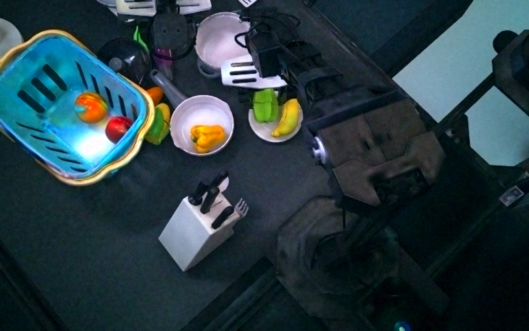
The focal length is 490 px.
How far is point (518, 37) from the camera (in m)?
0.939
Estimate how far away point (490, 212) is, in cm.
85.6
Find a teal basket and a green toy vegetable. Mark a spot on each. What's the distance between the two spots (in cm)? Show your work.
Teal basket: pixel (96, 143), depth ≈ 90.3 cm
Green toy vegetable: pixel (268, 111), depth ≈ 86.0 cm
Offset across the image ≈ 32.5 cm
Depth offset = 90.3 - 86.0 = 4.3 cm
Distance = sqrt(offset across the image^2 + depth offset^2) = sqrt(32.5^2 + 4.3^2) = 32.8 cm
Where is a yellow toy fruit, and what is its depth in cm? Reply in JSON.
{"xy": [291, 113], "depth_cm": 87.9}
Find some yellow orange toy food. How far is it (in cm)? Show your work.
Position in the image: (205, 138)
Edge pixels: (196, 142), (223, 129)
Apparent size = sqrt((223 - 196)^2 + (142 - 129)^2) = 30 px
Actual size ≈ 5.6 cm
Depth = focal length * actual size / apparent size = 490 * 5.6 / 30 = 91.5 cm
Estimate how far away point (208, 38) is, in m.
0.959
